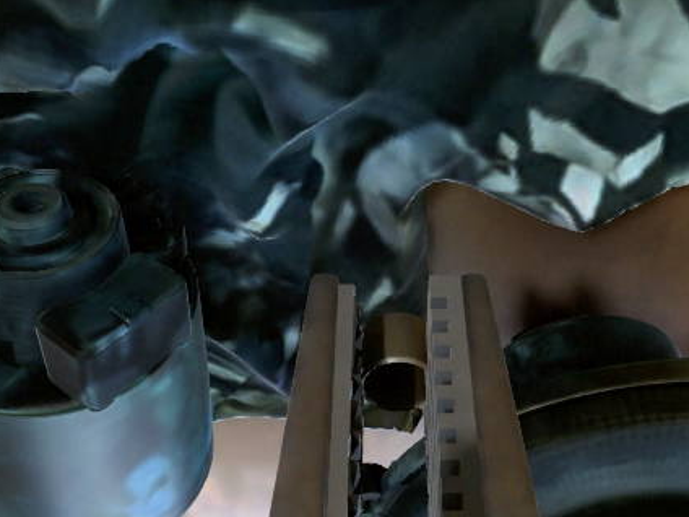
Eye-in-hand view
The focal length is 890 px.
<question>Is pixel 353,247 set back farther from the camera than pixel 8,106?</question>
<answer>yes</answer>
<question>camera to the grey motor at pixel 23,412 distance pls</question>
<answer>approximately 0.187 meters</answer>
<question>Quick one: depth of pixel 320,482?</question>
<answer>approximately 0.090 meters</answer>
